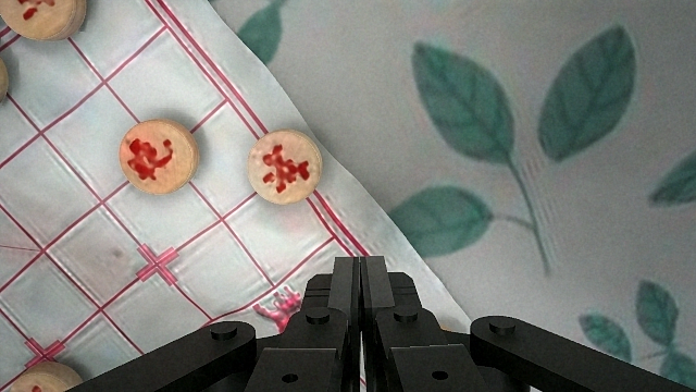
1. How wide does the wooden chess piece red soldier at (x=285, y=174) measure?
2.4 centimetres
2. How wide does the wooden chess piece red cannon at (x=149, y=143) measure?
2.5 centimetres
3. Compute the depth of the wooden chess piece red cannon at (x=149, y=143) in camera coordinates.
18.0 centimetres
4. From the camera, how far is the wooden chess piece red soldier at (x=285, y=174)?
18.2 centimetres
